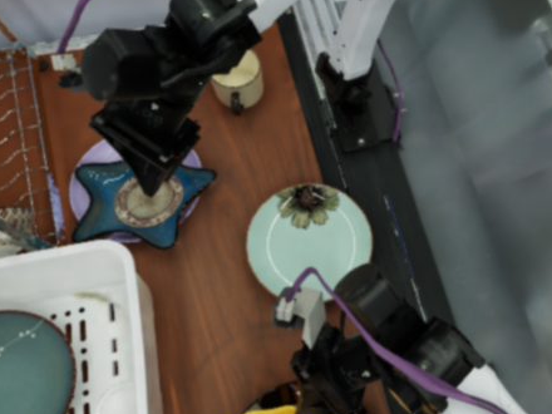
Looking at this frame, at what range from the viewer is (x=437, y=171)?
889 millimetres

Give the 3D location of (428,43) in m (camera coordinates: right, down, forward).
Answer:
(0.323, -0.350, 0.979)

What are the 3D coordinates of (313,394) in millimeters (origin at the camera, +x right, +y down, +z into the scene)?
(54, 222, 625)

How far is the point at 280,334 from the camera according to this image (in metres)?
0.83

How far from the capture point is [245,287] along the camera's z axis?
86.4cm

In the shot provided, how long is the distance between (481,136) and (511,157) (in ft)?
0.24

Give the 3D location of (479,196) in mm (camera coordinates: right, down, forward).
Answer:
(384, -20, 865)

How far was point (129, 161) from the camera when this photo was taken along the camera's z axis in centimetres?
69.0

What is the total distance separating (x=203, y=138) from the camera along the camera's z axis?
955 mm

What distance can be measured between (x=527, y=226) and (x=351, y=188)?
0.34 metres

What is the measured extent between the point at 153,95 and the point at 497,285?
2.032 feet

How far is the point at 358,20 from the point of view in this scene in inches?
26.79

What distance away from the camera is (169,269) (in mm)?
885

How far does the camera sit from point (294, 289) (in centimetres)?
55.0

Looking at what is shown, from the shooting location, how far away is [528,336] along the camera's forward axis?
781mm
